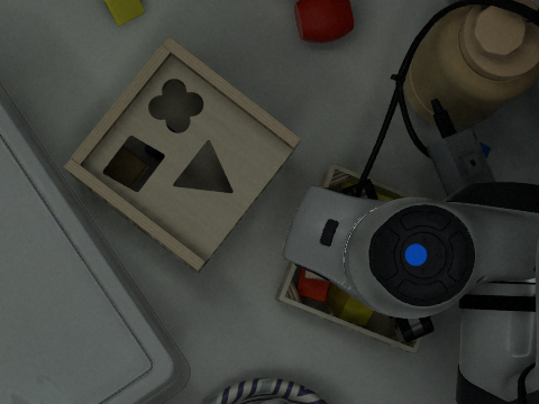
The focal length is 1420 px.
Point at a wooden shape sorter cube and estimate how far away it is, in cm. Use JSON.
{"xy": [216, 168], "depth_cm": 130.3}
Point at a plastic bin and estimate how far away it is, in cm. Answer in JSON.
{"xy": [160, 395], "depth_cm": 117.1}
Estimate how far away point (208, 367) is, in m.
1.295
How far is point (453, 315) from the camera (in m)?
1.325
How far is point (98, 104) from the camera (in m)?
1.300
